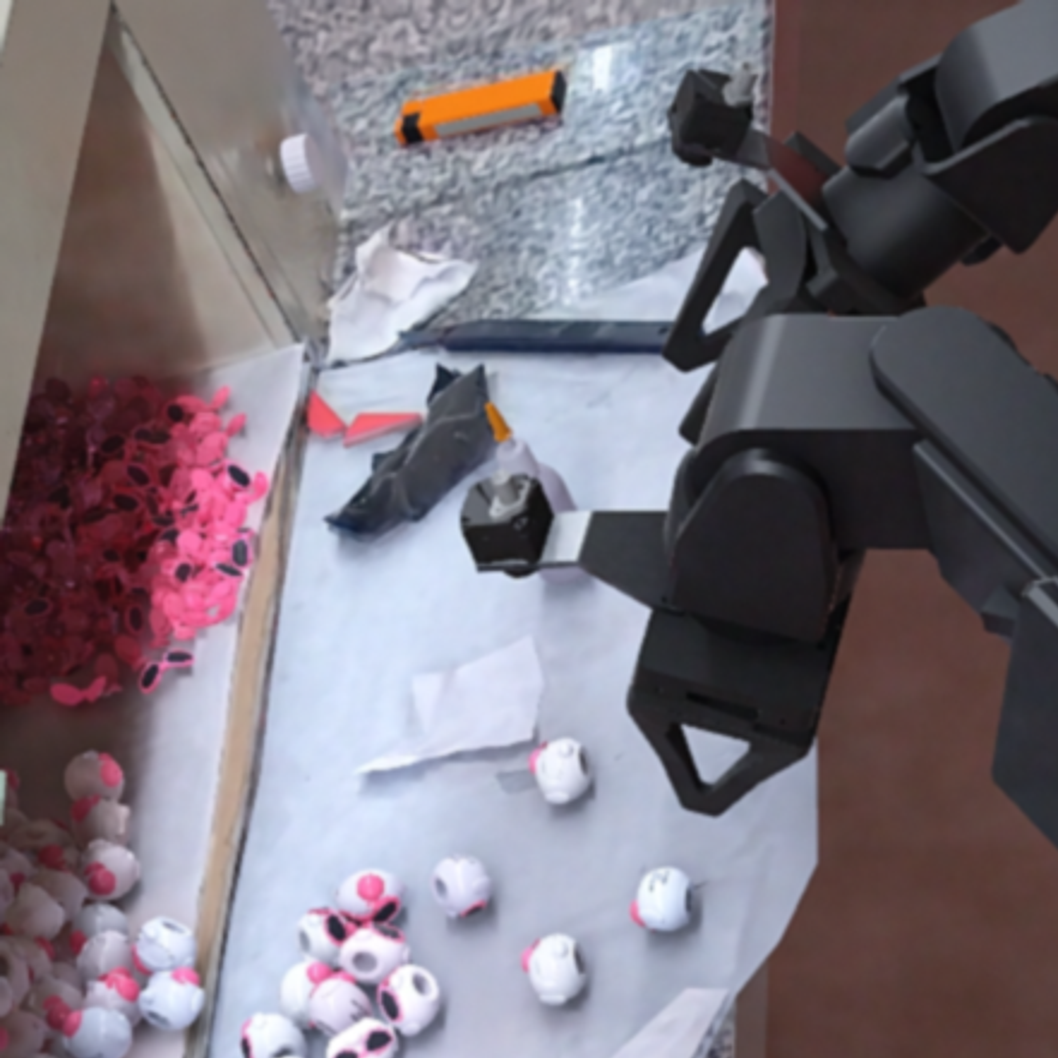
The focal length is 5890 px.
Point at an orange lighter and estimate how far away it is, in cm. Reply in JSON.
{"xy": [538, 89], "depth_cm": 264.9}
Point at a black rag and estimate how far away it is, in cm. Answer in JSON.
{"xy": [387, 497], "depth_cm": 246.3}
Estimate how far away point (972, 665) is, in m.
3.39
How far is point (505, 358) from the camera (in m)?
2.52
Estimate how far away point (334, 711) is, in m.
2.39
